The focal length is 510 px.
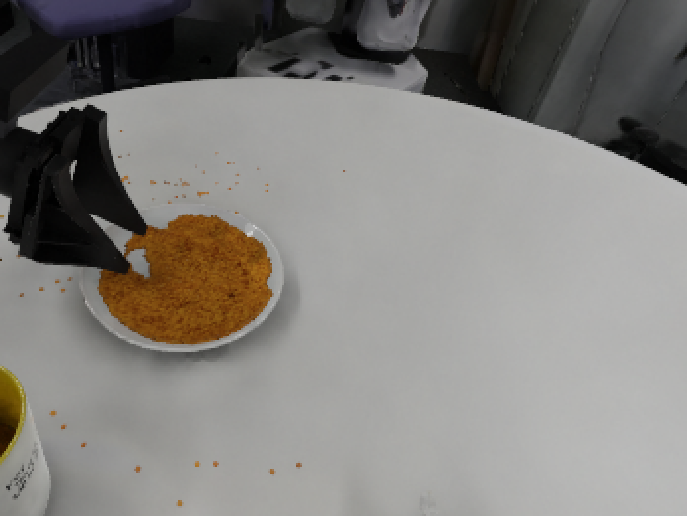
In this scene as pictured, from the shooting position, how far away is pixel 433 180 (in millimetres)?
686

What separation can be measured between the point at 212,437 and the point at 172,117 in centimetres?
47.5

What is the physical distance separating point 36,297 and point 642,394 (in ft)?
1.75

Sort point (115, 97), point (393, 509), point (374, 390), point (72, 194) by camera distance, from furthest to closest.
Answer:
point (115, 97) > point (374, 390) > point (393, 509) > point (72, 194)

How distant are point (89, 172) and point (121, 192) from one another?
0.03 m

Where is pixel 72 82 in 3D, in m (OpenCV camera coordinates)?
(-1.163, -0.750, 1.936)

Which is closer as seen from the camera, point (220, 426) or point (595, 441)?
point (220, 426)

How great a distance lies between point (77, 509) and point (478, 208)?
52.1 centimetres

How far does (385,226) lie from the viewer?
599mm

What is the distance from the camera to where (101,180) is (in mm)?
417

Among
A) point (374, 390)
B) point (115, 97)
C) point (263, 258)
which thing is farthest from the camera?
point (115, 97)

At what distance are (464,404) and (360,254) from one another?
179mm

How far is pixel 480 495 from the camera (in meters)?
0.40

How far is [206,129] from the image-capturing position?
67.9 centimetres

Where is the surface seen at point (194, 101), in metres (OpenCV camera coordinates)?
(-0.232, -0.241, 0.729)

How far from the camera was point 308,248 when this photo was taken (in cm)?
54.7

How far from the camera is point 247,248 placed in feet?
1.67

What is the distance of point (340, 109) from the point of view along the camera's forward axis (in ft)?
2.59

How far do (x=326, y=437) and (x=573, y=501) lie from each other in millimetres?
177

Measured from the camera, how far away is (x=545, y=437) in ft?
1.47

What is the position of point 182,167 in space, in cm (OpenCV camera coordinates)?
(-20.6, -11.6, 60.6)

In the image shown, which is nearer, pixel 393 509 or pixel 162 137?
pixel 393 509

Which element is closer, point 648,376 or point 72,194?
point 72,194
